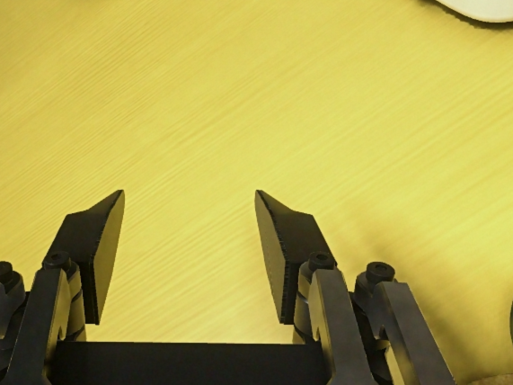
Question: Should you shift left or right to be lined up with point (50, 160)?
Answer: left

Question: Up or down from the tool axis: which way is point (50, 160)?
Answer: down

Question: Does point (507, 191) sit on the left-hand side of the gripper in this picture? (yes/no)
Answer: no

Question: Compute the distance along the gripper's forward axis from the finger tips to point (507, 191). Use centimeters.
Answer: 5.7 cm

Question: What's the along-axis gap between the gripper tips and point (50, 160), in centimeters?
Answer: 22.5 cm

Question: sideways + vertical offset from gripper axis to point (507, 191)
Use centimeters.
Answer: right 16.1 cm, down 2.4 cm

